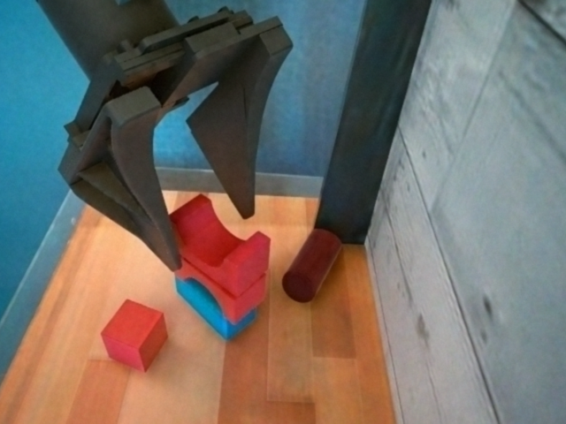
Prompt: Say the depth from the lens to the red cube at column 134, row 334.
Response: 28.2 centimeters, roughly.

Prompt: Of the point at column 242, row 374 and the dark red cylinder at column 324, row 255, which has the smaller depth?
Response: The point at column 242, row 374, I think.

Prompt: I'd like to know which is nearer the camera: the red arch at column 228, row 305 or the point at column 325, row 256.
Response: The red arch at column 228, row 305 sits closer.

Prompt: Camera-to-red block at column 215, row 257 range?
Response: It's about 28.2 centimeters away.

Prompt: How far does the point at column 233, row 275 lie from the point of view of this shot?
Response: That's 26.2 centimeters.

